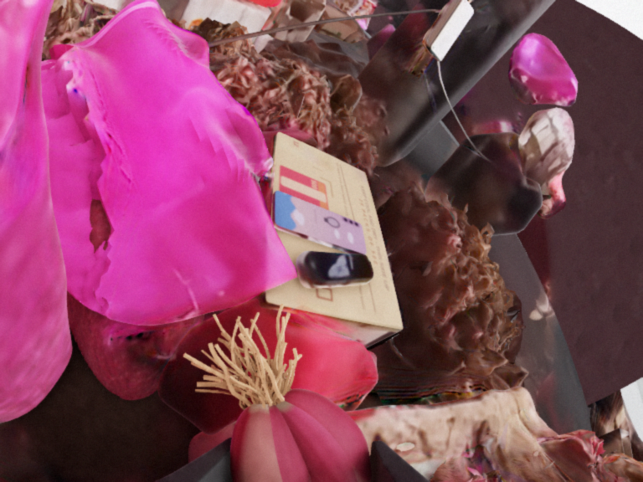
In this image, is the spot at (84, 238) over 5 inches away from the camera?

yes

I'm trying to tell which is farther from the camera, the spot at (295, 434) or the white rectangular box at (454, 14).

white rectangular box at (454, 14)

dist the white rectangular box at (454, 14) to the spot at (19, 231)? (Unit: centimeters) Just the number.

85.3

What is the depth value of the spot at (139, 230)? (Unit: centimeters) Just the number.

31.1

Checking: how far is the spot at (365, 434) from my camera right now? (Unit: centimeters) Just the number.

18.4

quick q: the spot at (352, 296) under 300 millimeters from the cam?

no

